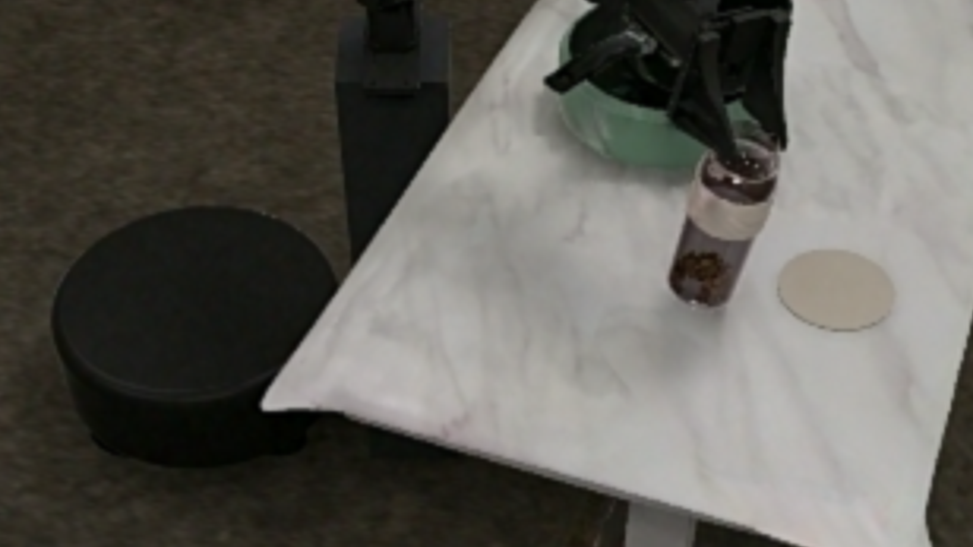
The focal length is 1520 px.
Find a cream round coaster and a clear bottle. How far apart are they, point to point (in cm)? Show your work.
Cream round coaster: at (854, 301), depth: about 162.2 cm
Clear bottle: at (737, 216), depth: about 147.7 cm
Offset in the image plane: about 16.1 cm
Depth offset = 162.2 - 147.7 = 14.5 cm
Straight-line distance = sqrt(offset in the image plane^2 + depth offset^2) = sqrt(16.1^2 + 14.5^2) = 21.7 cm
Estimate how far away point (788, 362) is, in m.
1.570
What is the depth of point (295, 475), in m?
2.404
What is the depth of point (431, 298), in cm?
162.6
